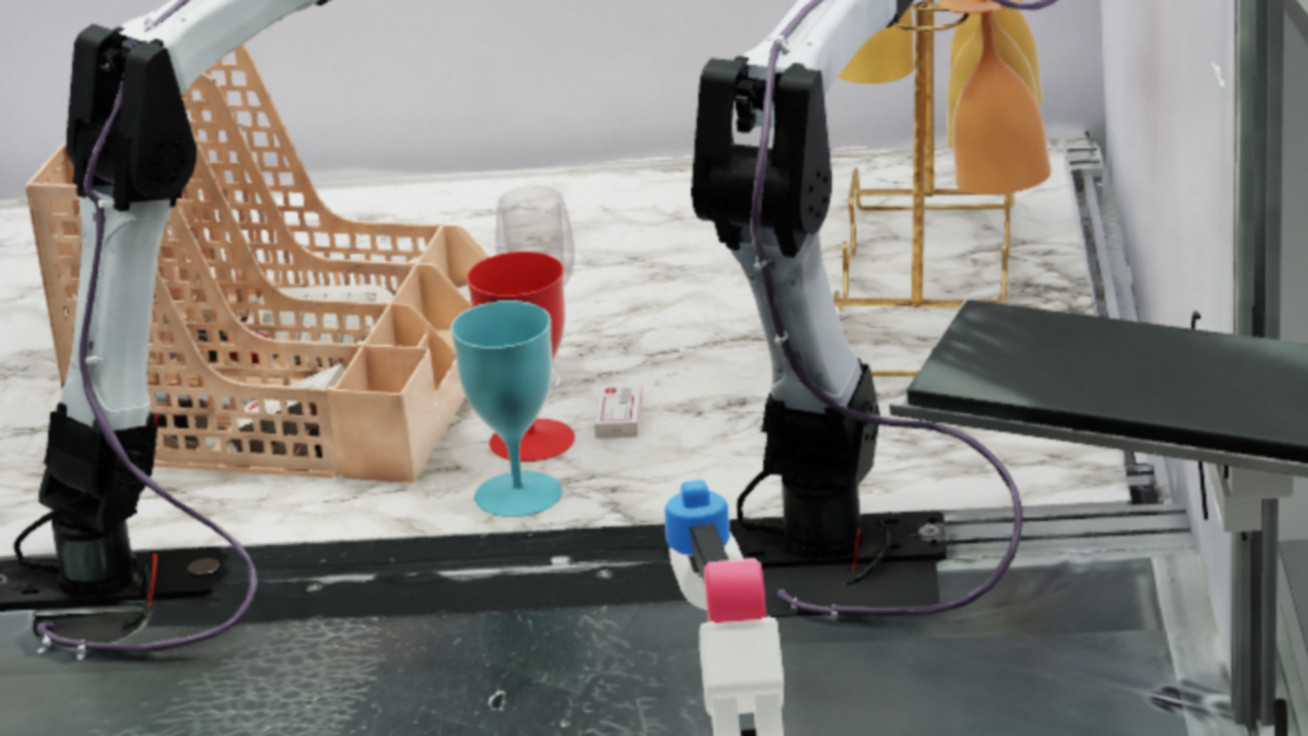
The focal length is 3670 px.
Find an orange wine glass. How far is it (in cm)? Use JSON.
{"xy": [984, 141], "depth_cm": 315.8}
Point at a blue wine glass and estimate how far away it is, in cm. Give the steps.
Position in the image: (512, 392)
Endpoints: (498, 302), (514, 516)
Apparent span = √((514 − 498)² + (516 − 302)²) = 215 px
True span ≈ 18.4 cm
Distance from the camera = focal length × true span / apparent span = 3670 × 18.4 / 215 = 314.1 cm
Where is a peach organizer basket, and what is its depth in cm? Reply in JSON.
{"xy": [375, 429], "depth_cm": 317.8}
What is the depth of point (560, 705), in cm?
286.2
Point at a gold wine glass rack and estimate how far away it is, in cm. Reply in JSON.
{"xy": [921, 86], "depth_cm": 318.5}
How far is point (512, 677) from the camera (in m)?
2.904
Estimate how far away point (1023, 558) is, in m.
2.982
